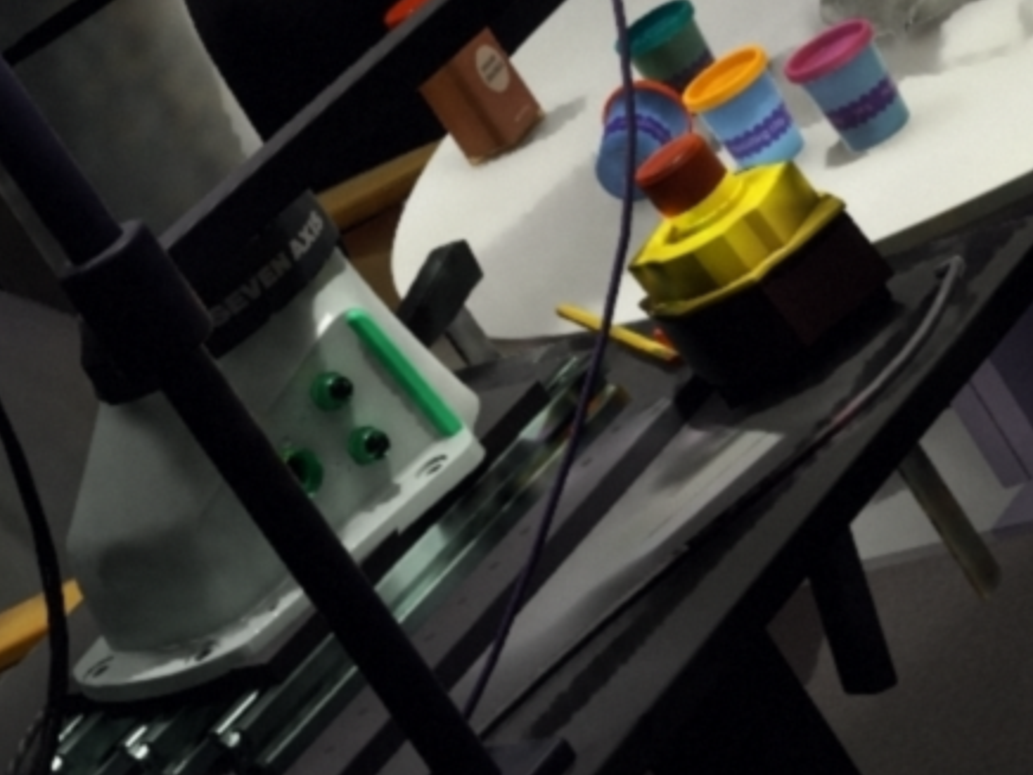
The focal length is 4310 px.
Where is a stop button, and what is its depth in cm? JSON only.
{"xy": [780, 268], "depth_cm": 189.5}
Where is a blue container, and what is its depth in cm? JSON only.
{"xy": [752, 122], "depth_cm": 227.6}
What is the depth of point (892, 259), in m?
1.984
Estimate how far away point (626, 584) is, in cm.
182.6
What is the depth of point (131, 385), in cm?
189.8
